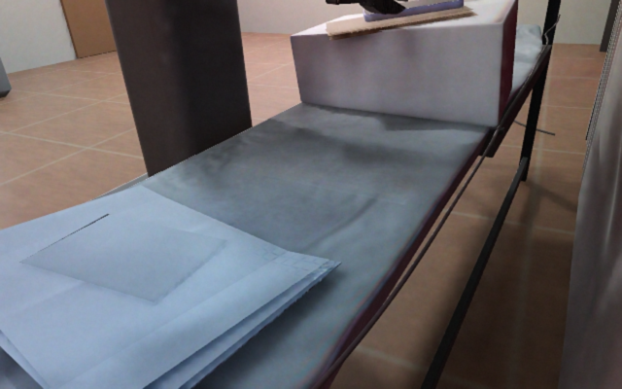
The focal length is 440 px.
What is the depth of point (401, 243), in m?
0.43
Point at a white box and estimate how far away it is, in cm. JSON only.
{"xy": [382, 75], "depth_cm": 75.1}
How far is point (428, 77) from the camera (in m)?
0.71
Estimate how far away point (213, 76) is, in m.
0.72
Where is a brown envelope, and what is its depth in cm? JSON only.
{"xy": [346, 24], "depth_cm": 76.0}
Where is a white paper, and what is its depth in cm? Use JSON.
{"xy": [74, 344], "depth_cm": 30.0}
